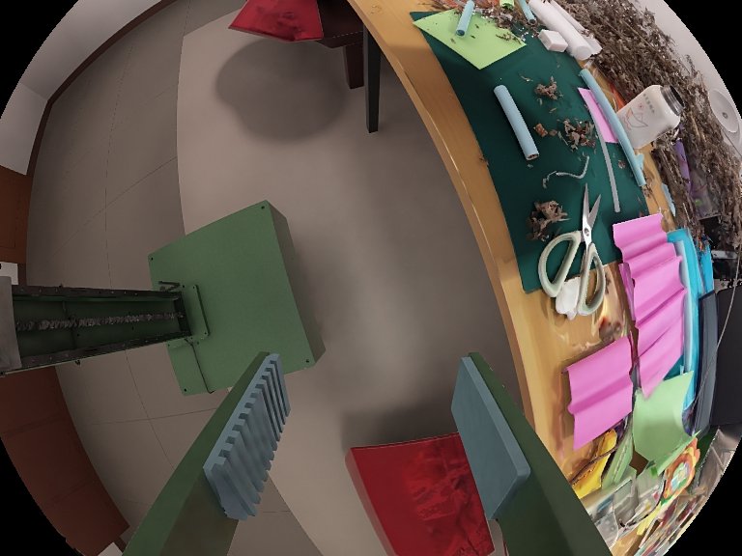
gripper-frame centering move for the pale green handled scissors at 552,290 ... Right: 7.8 inches, then down: 1.1 inches
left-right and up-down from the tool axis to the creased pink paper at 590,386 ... Right: 10.4 inches, then down: 5.3 inches
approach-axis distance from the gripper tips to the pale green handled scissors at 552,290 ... 6.8 inches
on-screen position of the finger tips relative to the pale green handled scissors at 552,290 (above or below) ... Below
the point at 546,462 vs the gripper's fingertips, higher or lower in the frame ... Lower
